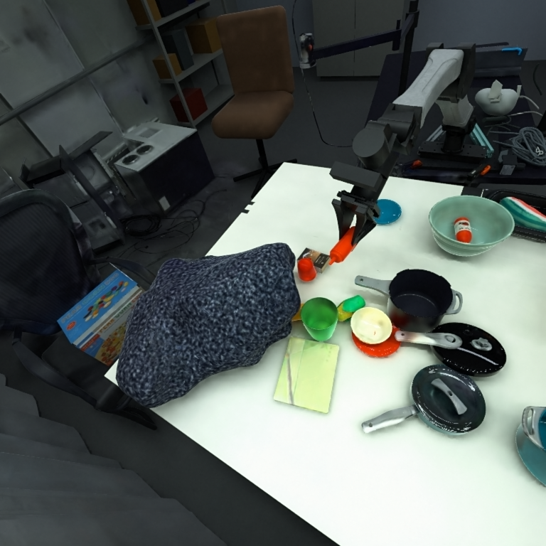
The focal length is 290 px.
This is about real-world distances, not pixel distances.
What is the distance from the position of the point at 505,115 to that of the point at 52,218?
173.8 cm

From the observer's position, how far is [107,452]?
1.326 m

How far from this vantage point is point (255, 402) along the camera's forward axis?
59.0 cm

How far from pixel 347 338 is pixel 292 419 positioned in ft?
0.660

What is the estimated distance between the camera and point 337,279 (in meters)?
0.739

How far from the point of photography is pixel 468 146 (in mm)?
979

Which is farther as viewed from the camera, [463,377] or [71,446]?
[71,446]

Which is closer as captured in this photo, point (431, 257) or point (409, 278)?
point (409, 278)

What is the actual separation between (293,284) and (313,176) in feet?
1.958

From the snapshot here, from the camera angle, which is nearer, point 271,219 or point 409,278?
point 409,278

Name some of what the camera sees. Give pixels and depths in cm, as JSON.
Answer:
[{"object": "brown chair", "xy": [267, 60], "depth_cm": 192.4}, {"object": "red squeeze bottle", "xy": [338, 257], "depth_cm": 62.8}, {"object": "dark blue cushion", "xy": [163, 345], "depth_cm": 57.1}, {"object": "toy stove", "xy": [151, 174], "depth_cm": 213.3}, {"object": "black saucepan", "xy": [419, 312], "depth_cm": 64.0}]

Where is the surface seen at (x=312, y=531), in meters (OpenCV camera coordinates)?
(0.139, 0.907, 1.031)

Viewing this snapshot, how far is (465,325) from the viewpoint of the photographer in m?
0.591

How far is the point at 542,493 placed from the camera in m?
0.432

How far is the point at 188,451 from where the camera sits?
1266mm

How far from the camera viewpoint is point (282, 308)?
1.829 ft

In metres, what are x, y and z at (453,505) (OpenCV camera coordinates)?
(0.272, 0.350, 0.442)

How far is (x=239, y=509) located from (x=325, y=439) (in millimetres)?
860
